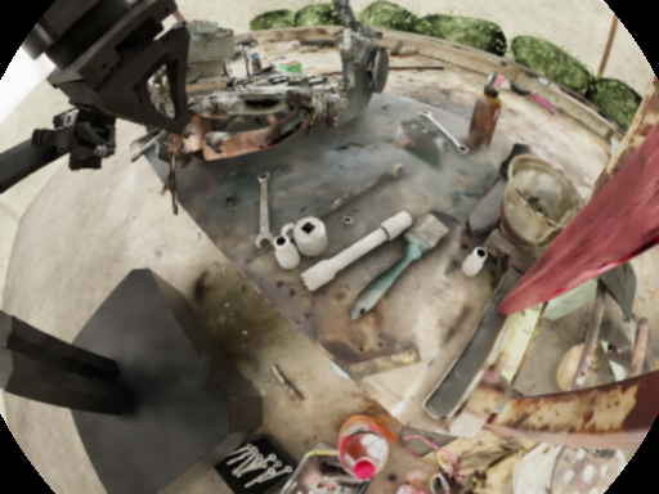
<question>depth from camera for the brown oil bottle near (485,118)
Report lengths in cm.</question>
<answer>33.2 cm</answer>
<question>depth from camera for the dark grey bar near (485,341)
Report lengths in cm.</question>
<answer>20.8 cm</answer>
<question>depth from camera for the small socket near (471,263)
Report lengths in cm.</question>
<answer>25.2 cm</answer>
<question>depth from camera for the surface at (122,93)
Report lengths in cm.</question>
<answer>8.2 cm</answer>
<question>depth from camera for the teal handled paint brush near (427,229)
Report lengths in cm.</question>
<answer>29.3 cm</answer>
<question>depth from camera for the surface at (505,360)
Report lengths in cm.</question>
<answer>20.8 cm</answer>
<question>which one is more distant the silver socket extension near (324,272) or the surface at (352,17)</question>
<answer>the surface at (352,17)</answer>
